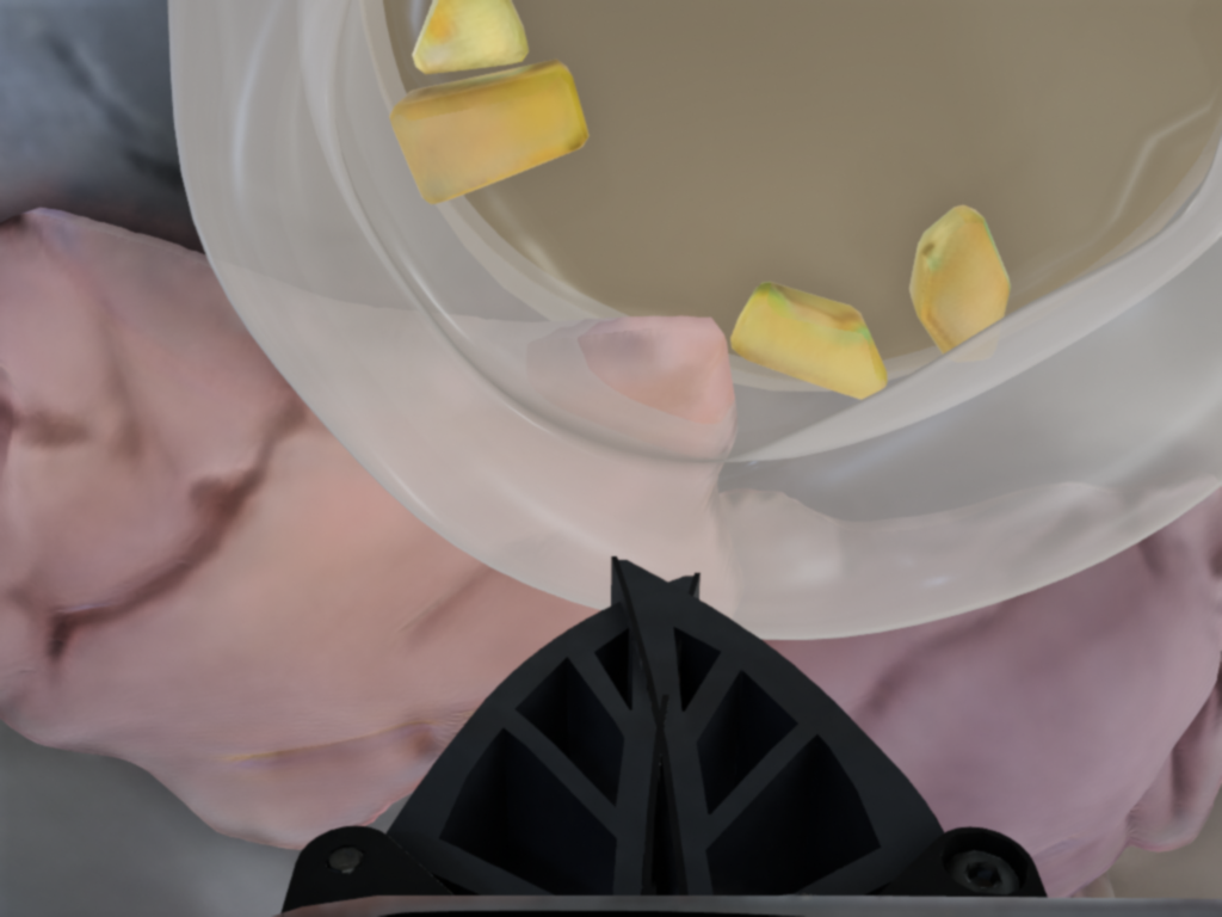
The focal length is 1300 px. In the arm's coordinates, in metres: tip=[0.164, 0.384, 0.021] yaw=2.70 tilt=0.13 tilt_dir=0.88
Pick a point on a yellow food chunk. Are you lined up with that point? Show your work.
Yellow food chunk: pixel (950, 253)
Going straight down, the gripper lands at: (656, 273)
Offset right in the image ≈ 0.047 m
Offset up in the image ≈ 0.010 m
Image right, in the arm's axes = (cos(yaw), sin(yaw)) = (cos(2.70), sin(2.70)) = (-0.904, 0.427)
Image up, in the arm's axes = (-sin(yaw), cos(yaw)) = (-0.427, -0.904)
Move = offset right · image right + offset up · image up = 0.047 · (-0.904, 0.427) + 0.010 · (-0.427, -0.904) = (-0.047, 0.011) m
Target = tip + move = (0.164, 0.384) + (-0.047, 0.011) = (0.117, 0.395) m
Distance to move = √((-0.047)² + 0.011²) = 0.048 m
Lined up (within 0.02 m)? 0.048 ≥ 0.02, so no
